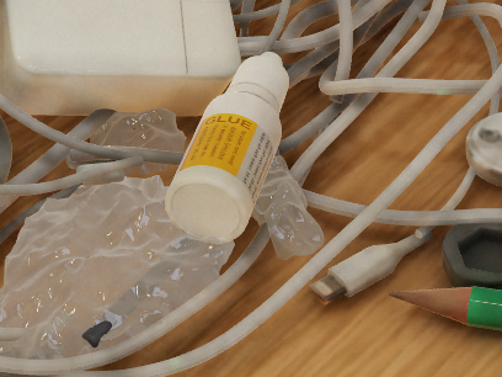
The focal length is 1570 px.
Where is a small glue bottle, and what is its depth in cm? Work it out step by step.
Position in the image: (211, 164)
Endpoints: (189, 145), (264, 180)
Size in the image = √((264 - 189)² + (180 - 145)²) = 83 px
True size ≈ 2.3 cm
Depth = focal length × true size / size in the image = 1570 × 2.3 / 83 = 43.5 cm
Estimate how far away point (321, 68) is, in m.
0.500
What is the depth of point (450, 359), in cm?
41.8
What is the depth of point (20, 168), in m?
0.485
